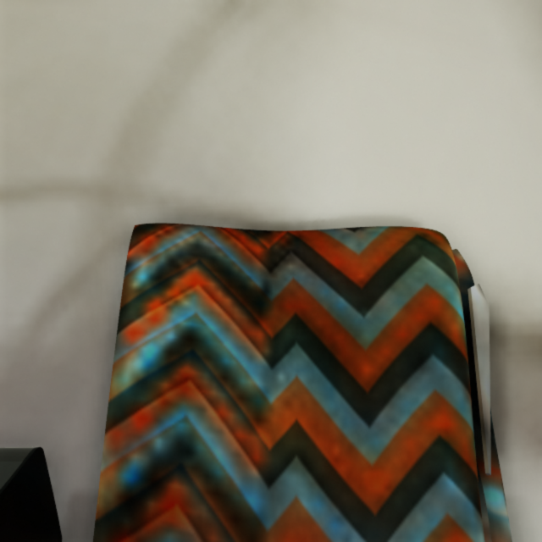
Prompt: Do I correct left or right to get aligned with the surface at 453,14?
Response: The surface at 453,14? right.

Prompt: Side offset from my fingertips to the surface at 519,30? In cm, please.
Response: 7.6 cm right or so.

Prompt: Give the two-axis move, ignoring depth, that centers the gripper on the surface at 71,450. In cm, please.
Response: Just 5.1 cm left and 0.9 cm down.

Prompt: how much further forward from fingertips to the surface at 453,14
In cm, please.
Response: That'd be 7.9 cm.

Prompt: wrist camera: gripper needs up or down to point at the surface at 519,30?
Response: Up.

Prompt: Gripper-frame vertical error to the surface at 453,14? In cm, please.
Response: That's 10.1 cm up, gripper frame.

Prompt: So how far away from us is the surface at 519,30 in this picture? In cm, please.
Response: It's 12.5 cm away.

